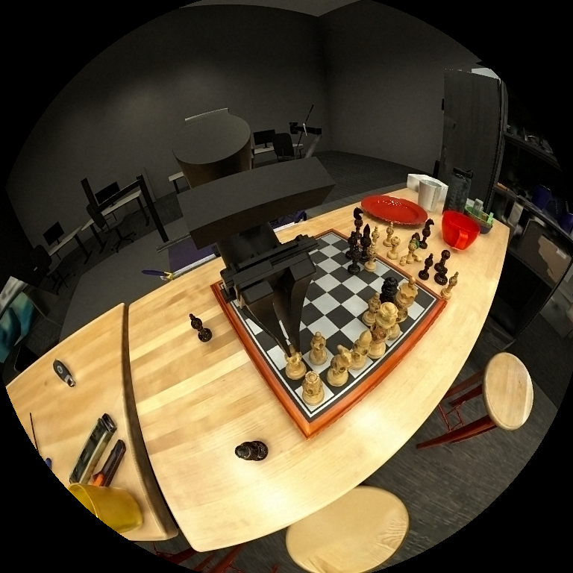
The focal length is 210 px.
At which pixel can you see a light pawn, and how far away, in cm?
[318,352], 27.9 cm

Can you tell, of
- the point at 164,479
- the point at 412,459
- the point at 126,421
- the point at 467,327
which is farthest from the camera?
the point at 412,459

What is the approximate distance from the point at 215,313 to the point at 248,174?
354 millimetres

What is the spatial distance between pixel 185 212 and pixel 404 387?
1.133 feet

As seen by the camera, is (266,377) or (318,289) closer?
(266,377)

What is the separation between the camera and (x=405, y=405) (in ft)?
0.773

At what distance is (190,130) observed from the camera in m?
0.108

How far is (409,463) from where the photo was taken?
2.349 ft

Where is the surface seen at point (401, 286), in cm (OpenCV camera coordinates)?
(15.1, 0.0, 24.2)

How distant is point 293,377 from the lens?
0.257 m

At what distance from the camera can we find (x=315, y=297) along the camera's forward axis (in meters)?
0.387

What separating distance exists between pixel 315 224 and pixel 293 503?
0.679 m

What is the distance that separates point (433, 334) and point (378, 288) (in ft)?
0.474

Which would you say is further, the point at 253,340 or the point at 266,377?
the point at 253,340

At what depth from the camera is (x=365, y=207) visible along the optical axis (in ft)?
2.147

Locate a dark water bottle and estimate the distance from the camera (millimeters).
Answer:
(459,183), 492 millimeters

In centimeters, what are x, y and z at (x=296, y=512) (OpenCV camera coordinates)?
(1.3, 29.0, 14.7)

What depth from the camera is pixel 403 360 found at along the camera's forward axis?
28.8cm

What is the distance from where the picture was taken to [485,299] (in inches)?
13.18
